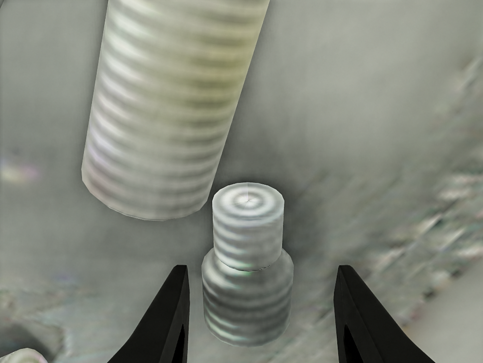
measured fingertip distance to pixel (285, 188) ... 2.5 cm
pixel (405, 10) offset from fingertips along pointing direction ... 2.0 cm
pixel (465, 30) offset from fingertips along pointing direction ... 1.9 cm
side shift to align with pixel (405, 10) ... right: 3.0 cm
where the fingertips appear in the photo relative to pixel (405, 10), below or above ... below
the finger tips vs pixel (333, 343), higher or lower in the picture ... higher
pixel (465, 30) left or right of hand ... right
